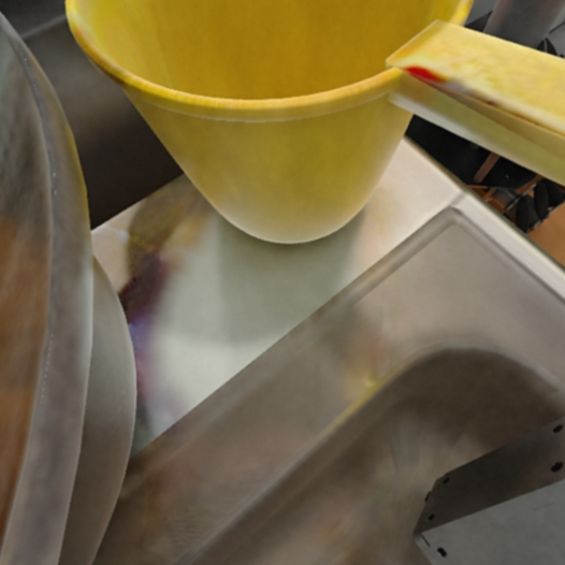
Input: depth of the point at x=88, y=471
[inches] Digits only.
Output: 4
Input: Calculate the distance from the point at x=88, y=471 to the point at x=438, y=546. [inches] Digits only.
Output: 6
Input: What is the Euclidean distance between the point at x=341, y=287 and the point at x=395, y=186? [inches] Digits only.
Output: 3
